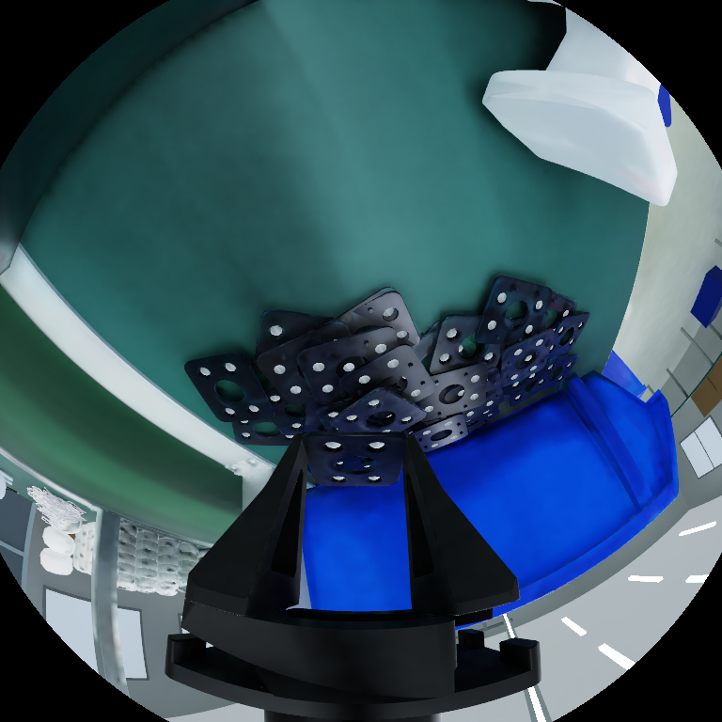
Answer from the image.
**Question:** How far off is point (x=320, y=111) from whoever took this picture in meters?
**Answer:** 0.077 m

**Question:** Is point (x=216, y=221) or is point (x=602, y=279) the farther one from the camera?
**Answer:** point (x=602, y=279)

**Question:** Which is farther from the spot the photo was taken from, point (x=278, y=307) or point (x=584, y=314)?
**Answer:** point (x=584, y=314)

